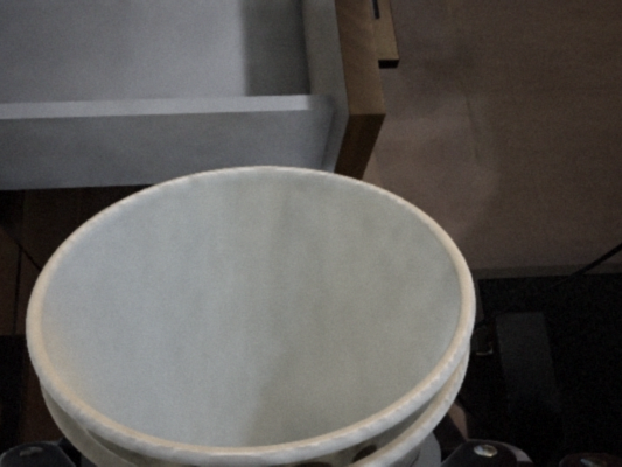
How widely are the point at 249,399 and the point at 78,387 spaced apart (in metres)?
0.078

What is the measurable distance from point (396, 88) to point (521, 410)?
66.9 centimetres

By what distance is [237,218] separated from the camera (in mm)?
173

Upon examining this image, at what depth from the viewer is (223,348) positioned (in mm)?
193

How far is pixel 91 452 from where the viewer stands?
0.364ft

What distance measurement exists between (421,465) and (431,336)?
1.35 inches

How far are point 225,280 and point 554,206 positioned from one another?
118.6 centimetres

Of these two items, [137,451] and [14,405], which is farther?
[14,405]

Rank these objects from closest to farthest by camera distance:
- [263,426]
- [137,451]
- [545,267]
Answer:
1. [137,451]
2. [263,426]
3. [545,267]

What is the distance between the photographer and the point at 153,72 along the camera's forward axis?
46.8 centimetres

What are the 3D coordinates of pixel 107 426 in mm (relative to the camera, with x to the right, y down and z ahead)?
(-32, 30, 103)

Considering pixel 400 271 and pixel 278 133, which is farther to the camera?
pixel 278 133

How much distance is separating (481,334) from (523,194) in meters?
0.333

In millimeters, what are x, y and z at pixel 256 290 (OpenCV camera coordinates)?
(-15, 16, 186)

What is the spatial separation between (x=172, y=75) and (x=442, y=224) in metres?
0.837

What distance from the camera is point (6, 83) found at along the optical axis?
453 millimetres

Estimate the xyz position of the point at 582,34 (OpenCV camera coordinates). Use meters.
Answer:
(0.579, -0.424, 1.429)

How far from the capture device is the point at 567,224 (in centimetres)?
125.1

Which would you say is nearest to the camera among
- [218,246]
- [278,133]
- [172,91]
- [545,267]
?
[218,246]

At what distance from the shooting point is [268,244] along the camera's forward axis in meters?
0.178

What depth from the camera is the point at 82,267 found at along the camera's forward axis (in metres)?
0.146

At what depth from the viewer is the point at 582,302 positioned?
1.187 metres

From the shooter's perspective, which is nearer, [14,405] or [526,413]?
[14,405]
